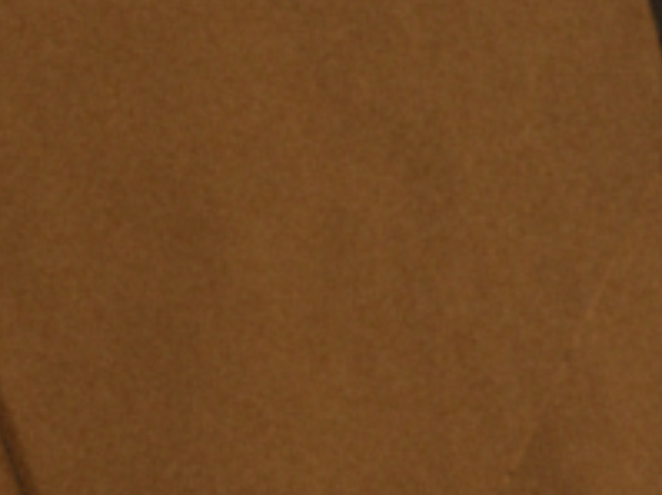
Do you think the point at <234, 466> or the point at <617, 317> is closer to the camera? the point at <234, 466>
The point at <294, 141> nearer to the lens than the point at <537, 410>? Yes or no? Yes
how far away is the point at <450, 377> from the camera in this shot The point at <450, 377> sits about 56.5cm away.
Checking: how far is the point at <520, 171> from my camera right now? That's 66.8cm.
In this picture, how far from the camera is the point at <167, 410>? Roughly 40.3cm from the viewpoint.
